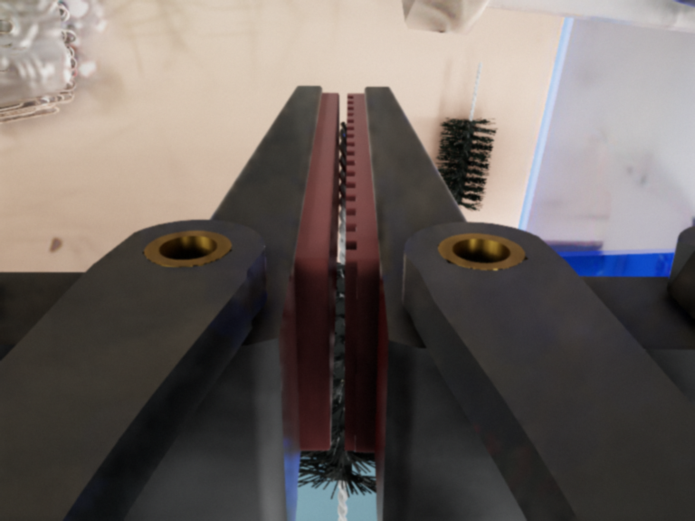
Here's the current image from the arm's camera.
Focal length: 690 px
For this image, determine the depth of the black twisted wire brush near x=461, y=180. 32.7 centimetres
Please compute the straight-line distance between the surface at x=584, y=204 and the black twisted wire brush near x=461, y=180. 37.8 centimetres
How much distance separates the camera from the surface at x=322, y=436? 6.8 centimetres
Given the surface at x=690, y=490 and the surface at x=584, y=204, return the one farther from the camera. the surface at x=584, y=204
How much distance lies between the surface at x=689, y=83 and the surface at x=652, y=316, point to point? 69.6 centimetres
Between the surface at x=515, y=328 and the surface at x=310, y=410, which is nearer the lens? the surface at x=515, y=328
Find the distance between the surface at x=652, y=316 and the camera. 5.0 centimetres
